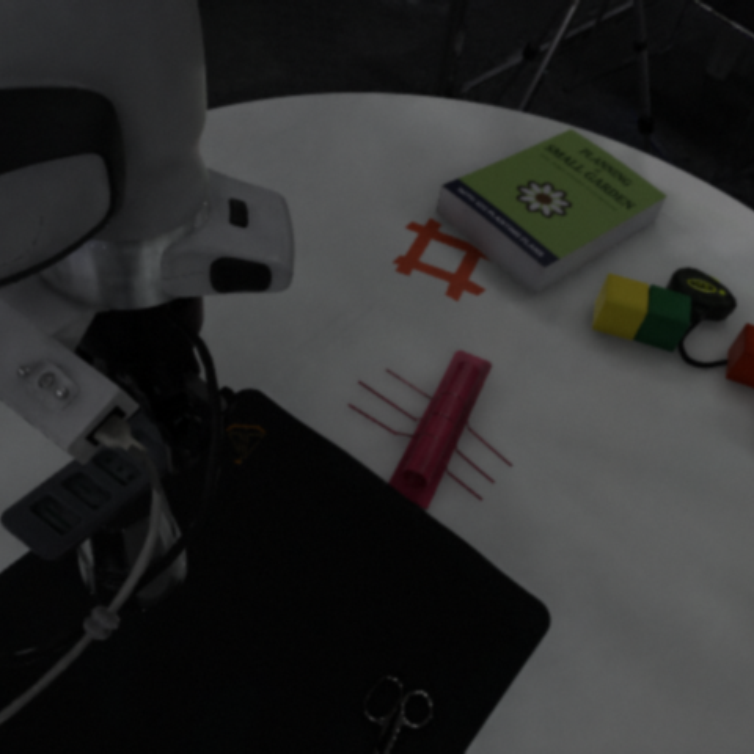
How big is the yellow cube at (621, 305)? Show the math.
Physical size ≈ 6.9 cm
Edges: (613, 335), (629, 278)
Apparent size = √((629 − 613)² + (335 − 278)²) = 59 px
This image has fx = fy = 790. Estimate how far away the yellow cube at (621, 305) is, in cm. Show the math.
Depth = focal length × physical size / apparent size = 790 × 6.9 / 59 = 92.4 cm
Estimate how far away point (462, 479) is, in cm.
76.5
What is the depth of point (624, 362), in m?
0.909
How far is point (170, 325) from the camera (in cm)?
43.2
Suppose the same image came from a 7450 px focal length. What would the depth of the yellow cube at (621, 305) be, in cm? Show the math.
Depth = focal length × physical size / apparent size = 7450 × 6.9 / 59 = 871.3 cm
